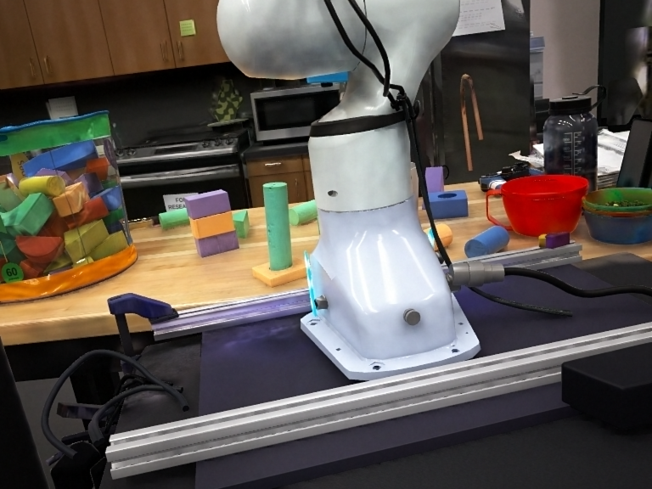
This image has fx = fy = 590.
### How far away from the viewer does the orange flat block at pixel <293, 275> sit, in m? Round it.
0.94

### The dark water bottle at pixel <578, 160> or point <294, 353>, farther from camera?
dark water bottle at pixel <578, 160>

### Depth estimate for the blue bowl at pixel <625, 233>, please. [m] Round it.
0.89

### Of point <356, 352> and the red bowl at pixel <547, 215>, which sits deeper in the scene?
red bowl at pixel <547, 215>

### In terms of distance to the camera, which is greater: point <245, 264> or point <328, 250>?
point <245, 264>

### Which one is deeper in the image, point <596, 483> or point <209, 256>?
point <209, 256>

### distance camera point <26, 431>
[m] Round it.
0.31

